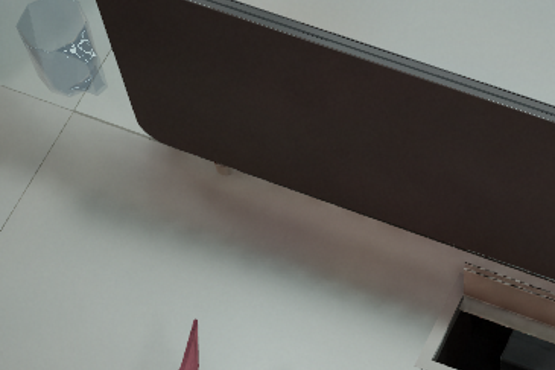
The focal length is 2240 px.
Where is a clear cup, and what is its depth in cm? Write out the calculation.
Location: (64, 32)
Edges: (31, 63), (92, 36)
Span in the image = sqrt((92 - 31)^2 + (63 - 36)^2) = 67 px
Real span: about 7.5 cm
Depth = focal length * real span / span in the image = 2240 * 7.5 / 67 = 250.7 cm
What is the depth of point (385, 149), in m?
2.327
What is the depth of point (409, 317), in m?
2.429
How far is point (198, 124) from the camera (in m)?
2.454
